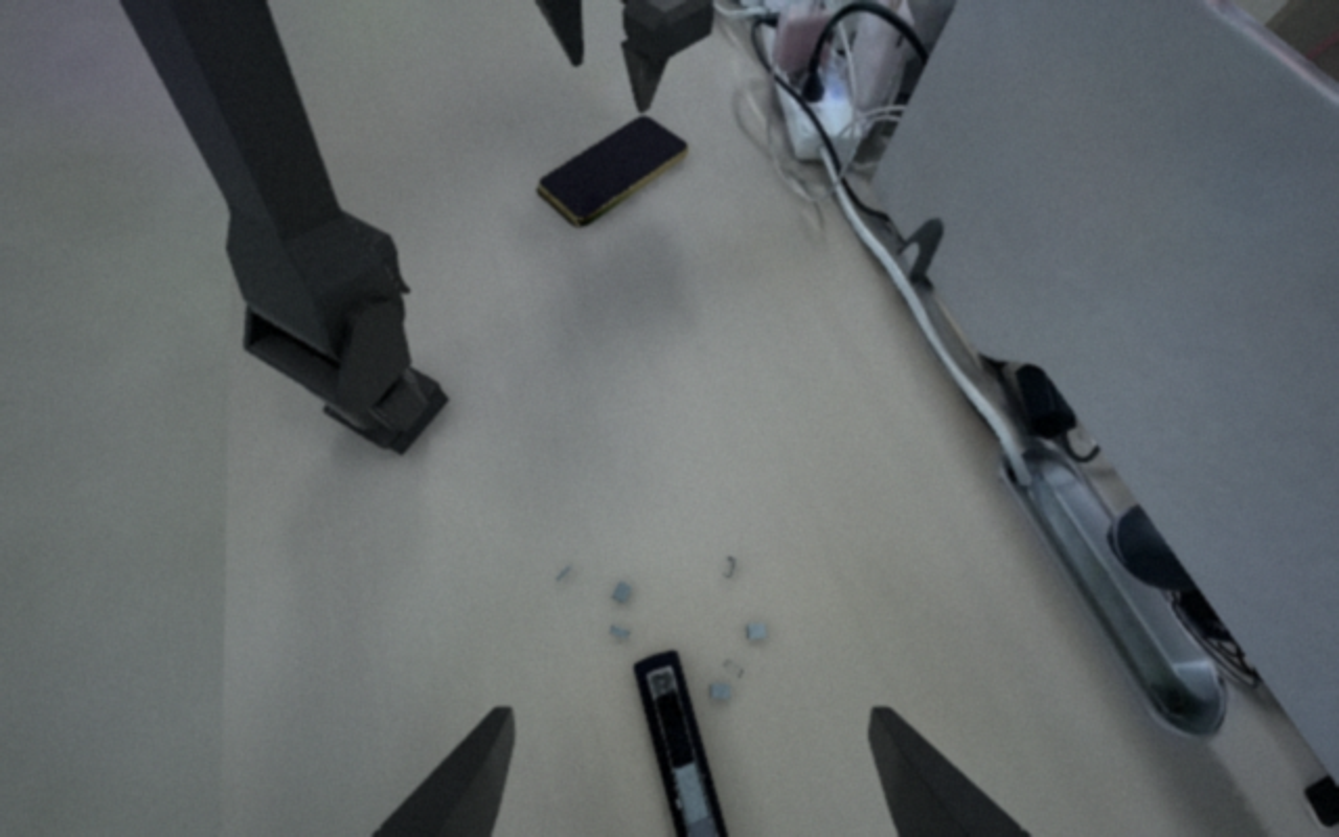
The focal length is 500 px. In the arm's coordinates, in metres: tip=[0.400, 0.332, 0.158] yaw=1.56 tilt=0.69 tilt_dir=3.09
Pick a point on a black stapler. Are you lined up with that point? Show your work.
Black stapler: pixel (660, 693)
Where the gripper would land if lowered straight down: (664, 671)
Error right in the picture ≈ -0.002 m
Error up in the picture ≈ -0.013 m
Picture right, in the arm's axes = (cos(yaw), sin(yaw)) = (cos(1.56), sin(1.56)) = (0.011, 1.000)
Picture up, in the arm's axes = (-sin(yaw), cos(yaw)) = (-1.000, 0.011)
Move = error right * picture right + error up * picture up = -0.002 * (0.011, 1.000) + (-0.013) * (-1.000, 0.011) = (0.013, -0.002) m
Target = tip + move = (0.400, 0.332) + (0.013, -0.002) = (0.413, 0.330) m
Length of the move = sqrt(0.013^2 + (-0.002)^2) = 0.013 m
Lined up (within 0.02 m)? 0.013 < 0.02, so yes
